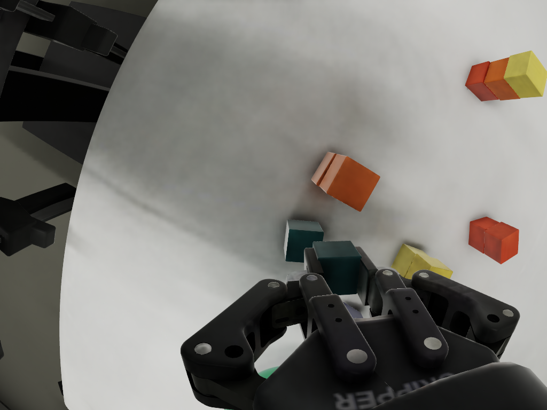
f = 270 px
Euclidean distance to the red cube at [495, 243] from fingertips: 16 centimeters
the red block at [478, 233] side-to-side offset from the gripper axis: 16 centimeters to the right
